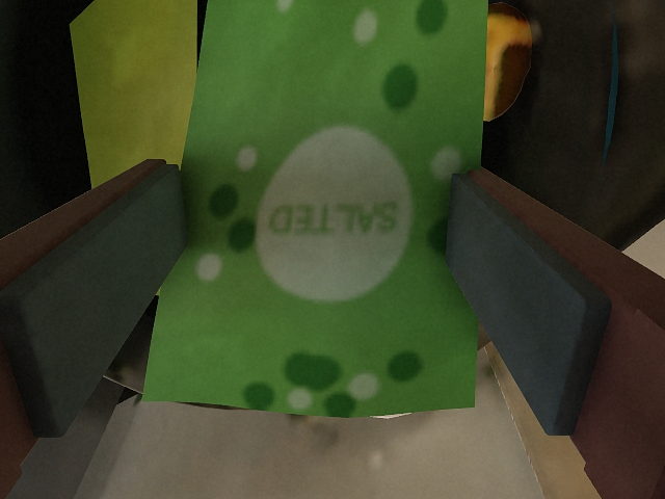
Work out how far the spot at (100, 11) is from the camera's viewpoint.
18.5 centimetres
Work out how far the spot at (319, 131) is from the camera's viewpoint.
9.9 centimetres
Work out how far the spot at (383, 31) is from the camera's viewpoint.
9.2 centimetres
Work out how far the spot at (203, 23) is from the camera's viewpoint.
20.7 centimetres
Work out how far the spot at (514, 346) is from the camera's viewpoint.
6.6 centimetres
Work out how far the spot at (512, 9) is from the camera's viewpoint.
18.9 centimetres
